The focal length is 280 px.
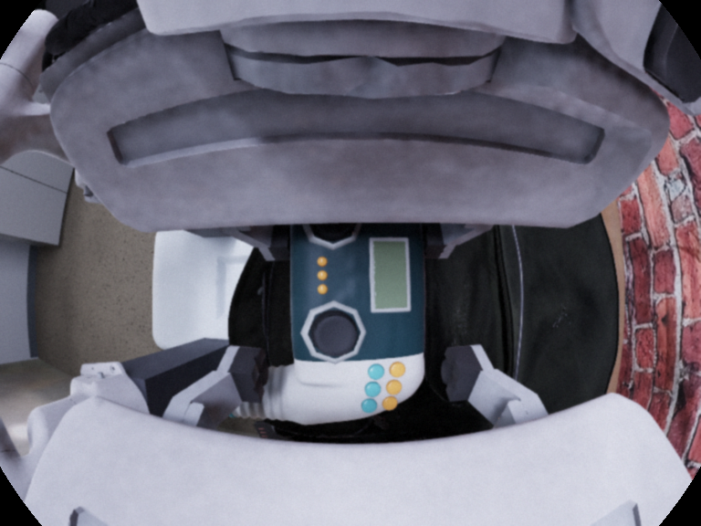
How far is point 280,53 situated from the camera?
0.110ft

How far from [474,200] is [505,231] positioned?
0.669 feet

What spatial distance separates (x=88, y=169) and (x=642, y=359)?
79.8 cm

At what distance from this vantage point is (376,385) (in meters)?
0.12

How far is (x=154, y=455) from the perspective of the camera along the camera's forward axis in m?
0.05

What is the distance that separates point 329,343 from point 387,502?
0.07 metres

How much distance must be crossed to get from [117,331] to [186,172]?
1.84 metres

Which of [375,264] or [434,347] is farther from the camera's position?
[434,347]

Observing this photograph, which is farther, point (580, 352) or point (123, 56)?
point (580, 352)

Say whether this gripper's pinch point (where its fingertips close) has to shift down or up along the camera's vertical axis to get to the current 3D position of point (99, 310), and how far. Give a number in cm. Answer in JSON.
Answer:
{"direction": "down", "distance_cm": 26.4}

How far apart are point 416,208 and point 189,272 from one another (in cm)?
101.9

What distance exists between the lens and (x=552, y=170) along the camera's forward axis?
0.216ft

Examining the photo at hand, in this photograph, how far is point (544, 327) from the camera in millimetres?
229

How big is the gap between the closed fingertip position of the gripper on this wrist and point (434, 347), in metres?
0.19

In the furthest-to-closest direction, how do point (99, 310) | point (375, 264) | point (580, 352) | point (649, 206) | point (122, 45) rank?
1. point (99, 310)
2. point (649, 206)
3. point (580, 352)
4. point (375, 264)
5. point (122, 45)

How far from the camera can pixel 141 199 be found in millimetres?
75

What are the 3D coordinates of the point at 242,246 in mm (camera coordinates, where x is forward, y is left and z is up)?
(916, 374, 58)

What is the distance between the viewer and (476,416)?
0.25m

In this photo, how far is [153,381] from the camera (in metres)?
0.42

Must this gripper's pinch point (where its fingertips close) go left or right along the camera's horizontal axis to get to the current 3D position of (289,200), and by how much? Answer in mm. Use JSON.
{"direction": "left", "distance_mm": 21}

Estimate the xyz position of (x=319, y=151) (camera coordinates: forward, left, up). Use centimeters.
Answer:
(6.5, 0.8, 2.8)

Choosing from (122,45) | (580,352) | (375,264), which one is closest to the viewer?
(122,45)

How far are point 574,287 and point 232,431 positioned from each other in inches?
60.09

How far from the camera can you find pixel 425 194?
8.0 cm

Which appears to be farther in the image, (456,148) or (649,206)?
(649,206)

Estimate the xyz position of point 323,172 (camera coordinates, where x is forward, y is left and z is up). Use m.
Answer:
(0.072, 0.007, 0.024)

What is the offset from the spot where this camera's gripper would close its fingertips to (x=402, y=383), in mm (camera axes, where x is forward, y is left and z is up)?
(9, -22, -16)
